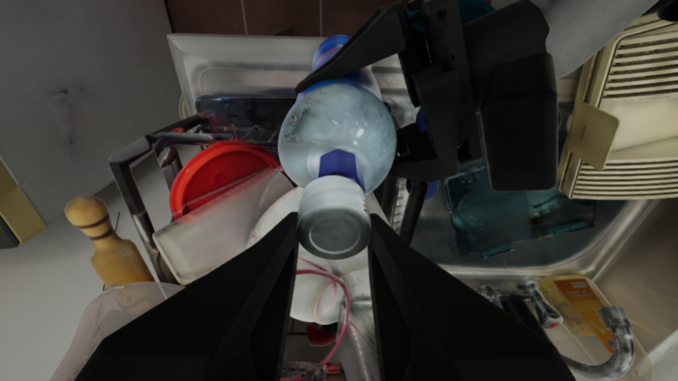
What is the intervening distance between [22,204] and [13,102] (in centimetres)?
20.7

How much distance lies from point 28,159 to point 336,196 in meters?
0.82

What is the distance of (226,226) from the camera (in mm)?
263

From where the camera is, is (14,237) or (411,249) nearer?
(411,249)

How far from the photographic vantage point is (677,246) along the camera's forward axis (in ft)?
1.53

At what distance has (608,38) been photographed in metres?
0.15

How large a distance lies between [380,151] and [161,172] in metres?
1.22

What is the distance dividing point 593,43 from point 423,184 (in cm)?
15.6

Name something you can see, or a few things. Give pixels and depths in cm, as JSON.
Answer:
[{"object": "wooden rolling pin", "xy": [112, 263], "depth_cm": 28.9}]

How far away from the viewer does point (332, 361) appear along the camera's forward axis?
530 mm

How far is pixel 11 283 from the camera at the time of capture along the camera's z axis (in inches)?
26.99

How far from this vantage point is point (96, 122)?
763 mm

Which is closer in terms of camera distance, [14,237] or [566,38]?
[566,38]

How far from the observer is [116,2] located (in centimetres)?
83.1

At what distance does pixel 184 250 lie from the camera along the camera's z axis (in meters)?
0.24

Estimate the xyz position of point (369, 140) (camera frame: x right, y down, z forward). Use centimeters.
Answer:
(1.7, -2.7, 15.3)

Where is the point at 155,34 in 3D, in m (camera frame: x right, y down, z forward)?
(-0.653, -0.559, 1.005)

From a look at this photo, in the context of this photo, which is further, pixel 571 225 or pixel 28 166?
pixel 28 166
